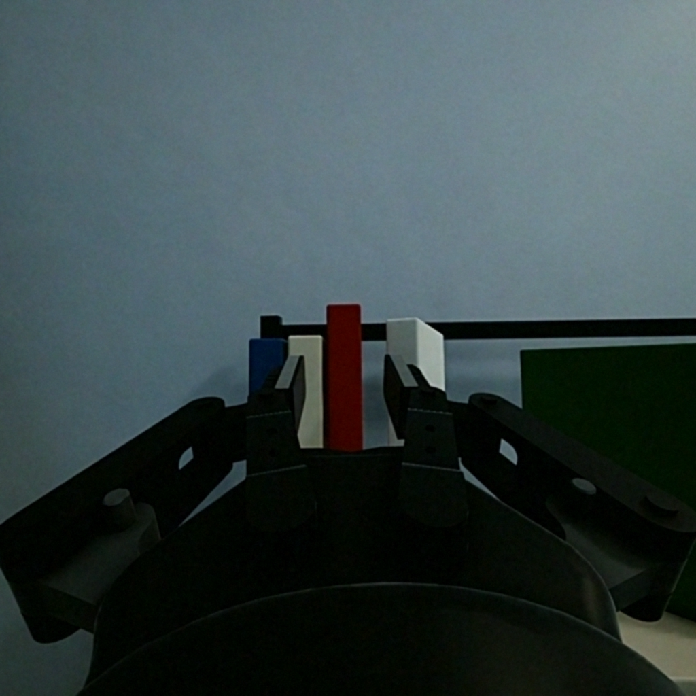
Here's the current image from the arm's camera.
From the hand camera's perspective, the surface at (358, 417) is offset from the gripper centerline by 52 millimetres down.
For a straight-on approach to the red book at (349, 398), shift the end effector 4 millimetres to the right and 40 millimetres down.
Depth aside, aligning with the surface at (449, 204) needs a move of 143 millimetres to the right and 93 millimetres up.
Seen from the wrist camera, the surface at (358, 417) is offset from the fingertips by 10 millimetres to the right.
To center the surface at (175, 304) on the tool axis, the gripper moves 214 millimetres to the left and 29 millimetres down.
